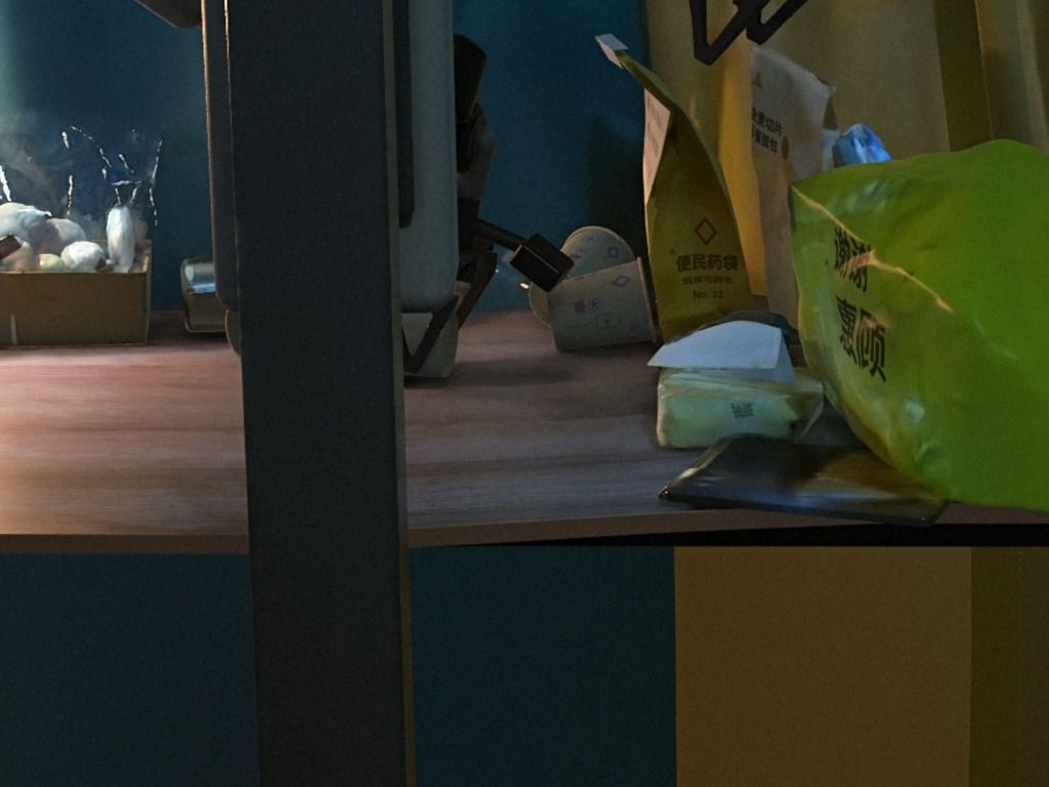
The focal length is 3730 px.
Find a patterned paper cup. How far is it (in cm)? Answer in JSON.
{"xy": [612, 319], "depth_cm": 309.0}
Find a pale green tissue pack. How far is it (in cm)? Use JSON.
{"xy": [720, 373], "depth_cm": 287.8}
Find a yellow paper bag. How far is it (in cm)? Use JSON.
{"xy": [690, 238], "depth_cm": 304.7}
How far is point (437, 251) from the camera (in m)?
2.602
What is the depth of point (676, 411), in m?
2.831
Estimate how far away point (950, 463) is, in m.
2.650
